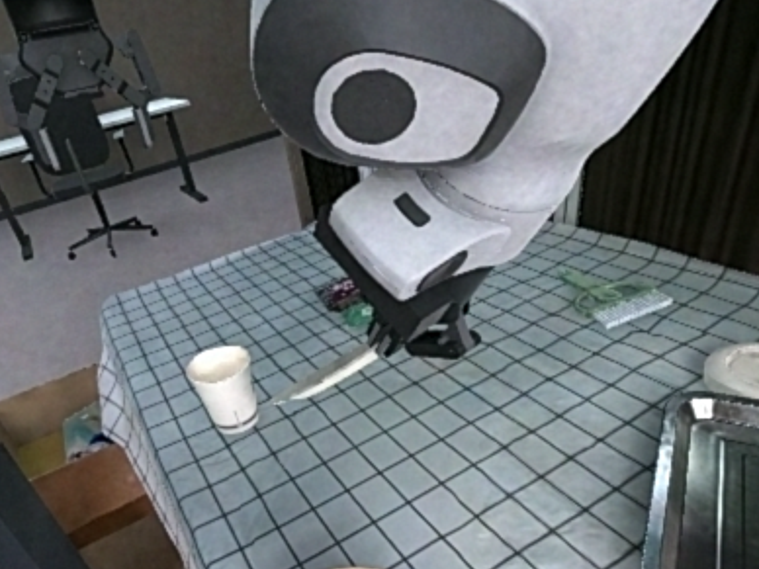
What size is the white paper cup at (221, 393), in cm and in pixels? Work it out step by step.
Real size ≈ 10.2 cm
Endpoints: (215, 348), (228, 433)
Size in pixels = sqrt((228 - 215)^2 + (433 - 348)^2) = 86 px
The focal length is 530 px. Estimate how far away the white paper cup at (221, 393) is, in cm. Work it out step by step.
Distance = focal length * real size / size in pixels = 530 * 10.2 / 86 = 62.9 cm
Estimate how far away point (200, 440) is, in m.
0.619
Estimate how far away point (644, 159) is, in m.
0.758
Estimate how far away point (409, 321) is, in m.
0.292
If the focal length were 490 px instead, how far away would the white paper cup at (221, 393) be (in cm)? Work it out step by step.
Distance = focal length * real size / size in pixels = 490 * 10.2 / 86 = 58.1 cm
